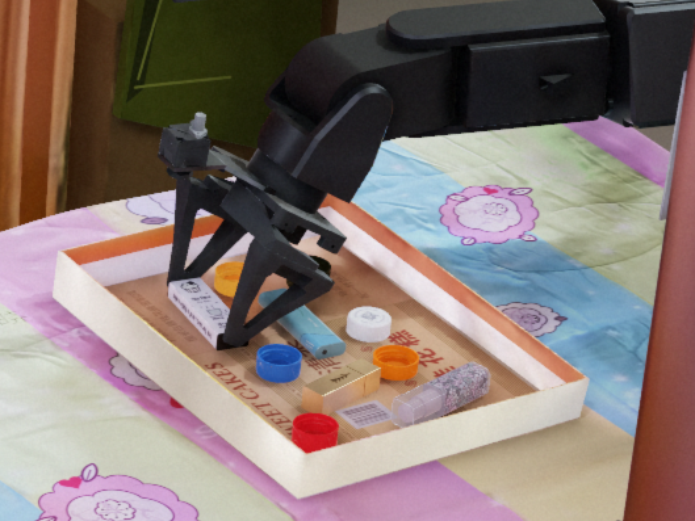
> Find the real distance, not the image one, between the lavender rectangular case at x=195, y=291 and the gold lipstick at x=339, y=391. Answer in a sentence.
The real-world distance between the lavender rectangular case at x=195, y=291 and the gold lipstick at x=339, y=391 is approximately 0.16m.
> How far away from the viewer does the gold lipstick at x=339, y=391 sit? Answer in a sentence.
The distance from the camera to the gold lipstick at x=339, y=391 is 3.38m.
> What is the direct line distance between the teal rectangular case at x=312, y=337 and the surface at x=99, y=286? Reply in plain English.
Straight-line distance, the teal rectangular case at x=312, y=337 to the surface at x=99, y=286: 0.15m.
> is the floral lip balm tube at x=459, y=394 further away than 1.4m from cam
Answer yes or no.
Yes.
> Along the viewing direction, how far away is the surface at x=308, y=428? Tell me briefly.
The surface at x=308, y=428 appears at a camera distance of 3.36m.
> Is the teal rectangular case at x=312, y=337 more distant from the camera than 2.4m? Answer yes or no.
Yes.
